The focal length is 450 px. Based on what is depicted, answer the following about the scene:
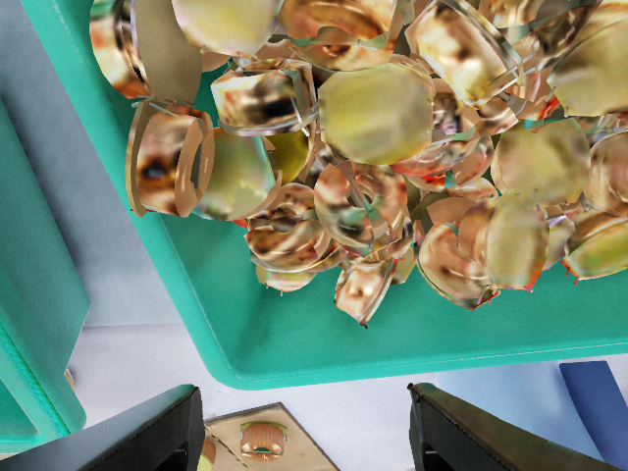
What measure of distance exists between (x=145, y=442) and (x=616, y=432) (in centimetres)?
21.5

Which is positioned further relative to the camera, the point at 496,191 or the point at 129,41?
the point at 496,191

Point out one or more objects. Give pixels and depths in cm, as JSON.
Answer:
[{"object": "copper coil", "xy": [255, 445], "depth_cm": 29.6}]

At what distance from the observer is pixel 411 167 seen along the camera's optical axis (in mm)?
139

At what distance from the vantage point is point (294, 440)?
0.32m

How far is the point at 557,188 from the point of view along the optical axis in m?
0.15

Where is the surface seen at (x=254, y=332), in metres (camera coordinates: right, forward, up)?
(-0.027, 0.205, -0.045)

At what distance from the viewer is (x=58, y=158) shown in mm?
191

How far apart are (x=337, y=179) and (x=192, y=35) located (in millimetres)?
59

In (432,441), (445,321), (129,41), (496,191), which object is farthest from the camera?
(445,321)

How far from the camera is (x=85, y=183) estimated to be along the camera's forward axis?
19.9cm

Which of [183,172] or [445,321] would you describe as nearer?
[183,172]

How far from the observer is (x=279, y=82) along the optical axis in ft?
0.39

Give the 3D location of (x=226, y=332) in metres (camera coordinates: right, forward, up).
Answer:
(-0.037, 0.185, -0.040)

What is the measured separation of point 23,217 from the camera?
0.18 m

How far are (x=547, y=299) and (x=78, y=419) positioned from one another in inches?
8.14

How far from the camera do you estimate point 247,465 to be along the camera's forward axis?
343mm

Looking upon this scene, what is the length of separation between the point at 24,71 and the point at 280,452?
26.6cm
